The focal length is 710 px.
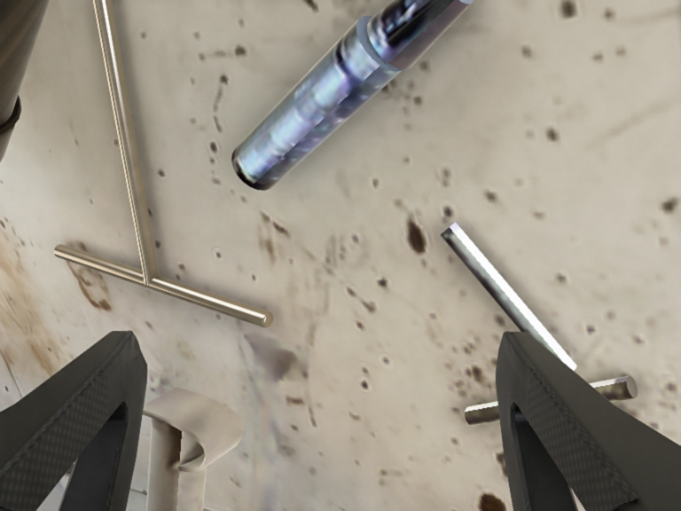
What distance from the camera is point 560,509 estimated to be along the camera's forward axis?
0.409 feet

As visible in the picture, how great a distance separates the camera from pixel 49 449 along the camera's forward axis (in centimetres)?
10.0

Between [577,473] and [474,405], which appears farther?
[474,405]

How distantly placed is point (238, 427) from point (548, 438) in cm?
22.4

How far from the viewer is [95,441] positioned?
13.1 cm

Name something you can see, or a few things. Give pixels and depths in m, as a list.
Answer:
- shiny blue-grey cylinder (343, 65): 0.285 m
- metal pin (457, 244): 0.311 m

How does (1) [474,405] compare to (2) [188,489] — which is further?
(1) [474,405]

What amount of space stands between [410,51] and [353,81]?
0.086ft

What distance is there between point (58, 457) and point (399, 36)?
0.696 ft

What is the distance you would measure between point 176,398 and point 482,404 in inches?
5.75

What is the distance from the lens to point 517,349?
13.0 cm

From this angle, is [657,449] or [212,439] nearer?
[657,449]

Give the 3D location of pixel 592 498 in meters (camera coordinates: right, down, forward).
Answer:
(0.034, 0.032, 0.095)

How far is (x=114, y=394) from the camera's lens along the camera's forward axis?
12.6 centimetres

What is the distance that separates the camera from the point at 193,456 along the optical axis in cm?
31.9

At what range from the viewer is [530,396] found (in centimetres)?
12.1

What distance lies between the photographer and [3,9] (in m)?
0.17

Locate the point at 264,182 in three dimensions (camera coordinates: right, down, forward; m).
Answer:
(-0.037, -0.035, 0.345)
